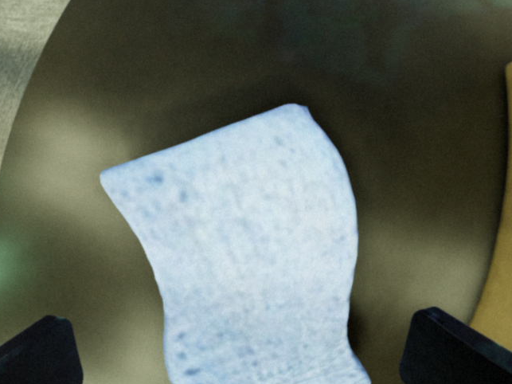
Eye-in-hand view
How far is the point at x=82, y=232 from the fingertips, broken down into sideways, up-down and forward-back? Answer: 6.1 centimeters to the left, 2.2 centimeters up, 3.3 centimeters forward
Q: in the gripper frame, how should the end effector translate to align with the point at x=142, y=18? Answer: 4.0 centimeters to the left, 11.0 centimeters up
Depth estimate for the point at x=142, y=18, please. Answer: approximately 10.0 centimeters
